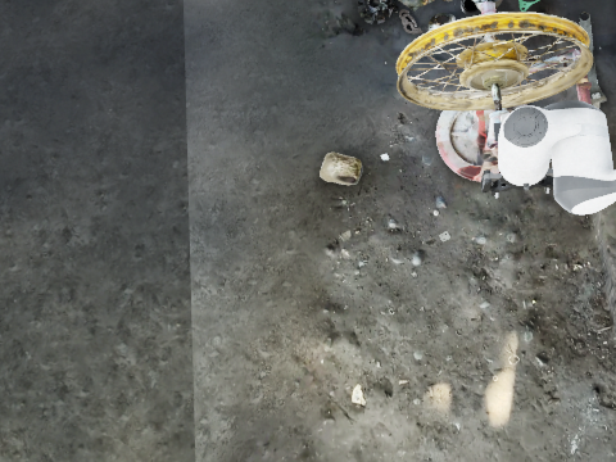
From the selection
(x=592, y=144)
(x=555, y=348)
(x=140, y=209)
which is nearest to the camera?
(x=592, y=144)

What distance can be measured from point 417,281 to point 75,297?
770 mm

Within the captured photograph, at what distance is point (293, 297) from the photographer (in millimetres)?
2589

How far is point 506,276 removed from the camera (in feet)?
8.287

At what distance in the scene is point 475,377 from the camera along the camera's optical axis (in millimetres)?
2475

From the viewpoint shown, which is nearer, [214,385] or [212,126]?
[214,385]

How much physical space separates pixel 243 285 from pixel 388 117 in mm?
500

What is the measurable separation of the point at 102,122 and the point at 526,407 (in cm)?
117.3

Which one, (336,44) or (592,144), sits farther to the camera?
(336,44)

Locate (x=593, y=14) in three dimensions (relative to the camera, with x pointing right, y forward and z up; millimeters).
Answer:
(630, 2603, 477)

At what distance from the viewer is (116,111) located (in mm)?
2788

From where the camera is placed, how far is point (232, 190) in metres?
2.683

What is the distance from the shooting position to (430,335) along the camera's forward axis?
2.516 m

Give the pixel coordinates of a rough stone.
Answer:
[343,164]

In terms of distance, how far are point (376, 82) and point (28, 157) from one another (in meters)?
0.832

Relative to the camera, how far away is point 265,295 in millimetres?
2601

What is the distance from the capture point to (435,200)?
8.528 feet

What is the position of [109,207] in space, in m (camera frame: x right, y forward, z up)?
(-0.454, 2.720, 0.054)
